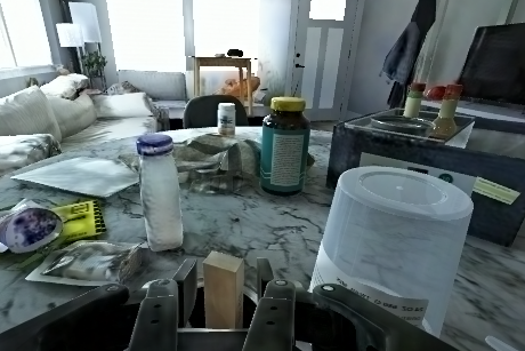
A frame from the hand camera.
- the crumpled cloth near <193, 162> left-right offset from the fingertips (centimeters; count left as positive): 8
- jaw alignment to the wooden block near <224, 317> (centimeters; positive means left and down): 0, 4
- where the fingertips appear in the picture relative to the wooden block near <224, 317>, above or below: above
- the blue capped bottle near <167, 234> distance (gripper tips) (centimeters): 19
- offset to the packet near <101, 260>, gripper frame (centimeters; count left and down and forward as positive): 14, 3, 13
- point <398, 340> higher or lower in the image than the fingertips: lower
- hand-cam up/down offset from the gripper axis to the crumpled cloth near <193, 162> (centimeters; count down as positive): -8
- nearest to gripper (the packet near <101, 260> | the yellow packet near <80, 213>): packet
